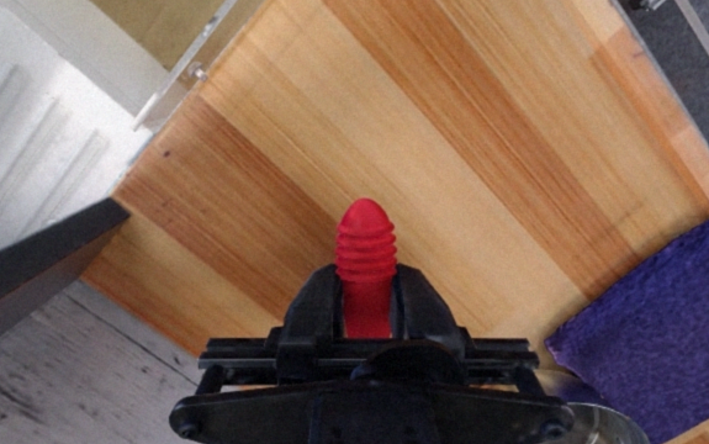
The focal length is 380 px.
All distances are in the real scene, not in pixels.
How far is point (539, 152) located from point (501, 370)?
0.321 ft

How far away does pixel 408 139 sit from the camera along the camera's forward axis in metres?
0.166

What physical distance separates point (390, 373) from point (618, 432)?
0.174m

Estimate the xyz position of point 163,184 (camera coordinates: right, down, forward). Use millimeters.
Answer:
(-85, -17, 172)

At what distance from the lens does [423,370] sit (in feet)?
0.335

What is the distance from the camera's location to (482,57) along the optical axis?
0.154 m

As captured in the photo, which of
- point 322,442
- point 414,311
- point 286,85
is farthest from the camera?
point 286,85

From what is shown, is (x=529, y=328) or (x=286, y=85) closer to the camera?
(x=286, y=85)

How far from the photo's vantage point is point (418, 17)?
14.9 centimetres

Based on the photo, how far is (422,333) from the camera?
4.38 inches

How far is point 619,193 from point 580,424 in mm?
139

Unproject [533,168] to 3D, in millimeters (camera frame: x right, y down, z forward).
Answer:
(79, -24, 170)

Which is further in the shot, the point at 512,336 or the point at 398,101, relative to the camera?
the point at 512,336

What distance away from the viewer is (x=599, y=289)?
0.630ft

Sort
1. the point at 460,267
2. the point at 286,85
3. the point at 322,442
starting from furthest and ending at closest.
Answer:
1. the point at 460,267
2. the point at 286,85
3. the point at 322,442

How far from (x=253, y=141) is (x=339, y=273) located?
6.9 cm

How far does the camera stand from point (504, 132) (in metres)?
0.165

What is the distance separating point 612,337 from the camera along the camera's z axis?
0.631 ft

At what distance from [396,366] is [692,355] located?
190 millimetres

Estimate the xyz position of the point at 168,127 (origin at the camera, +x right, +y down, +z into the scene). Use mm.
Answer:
(-79, -40, 163)

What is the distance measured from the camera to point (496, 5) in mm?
148
